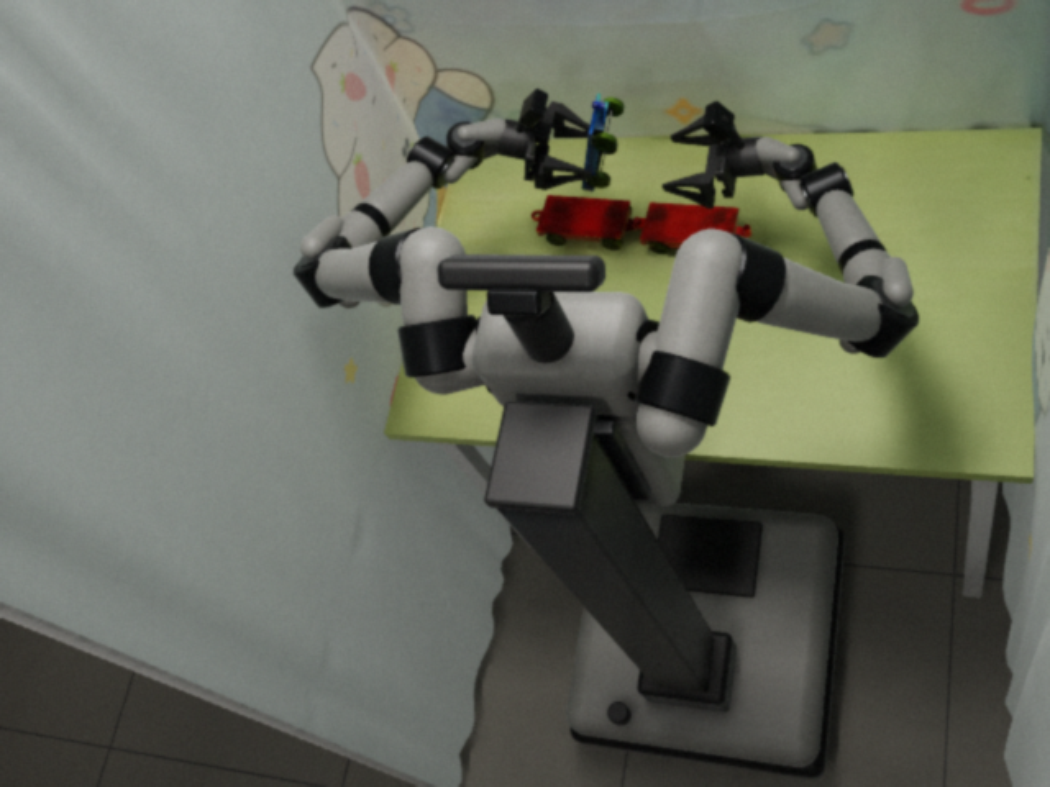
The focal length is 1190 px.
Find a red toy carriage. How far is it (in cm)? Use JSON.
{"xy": [602, 222], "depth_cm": 200.6}
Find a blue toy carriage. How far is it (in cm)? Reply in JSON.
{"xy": [594, 150], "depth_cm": 175.8}
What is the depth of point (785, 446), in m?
1.785
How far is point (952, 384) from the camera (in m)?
1.752
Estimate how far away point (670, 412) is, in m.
1.306
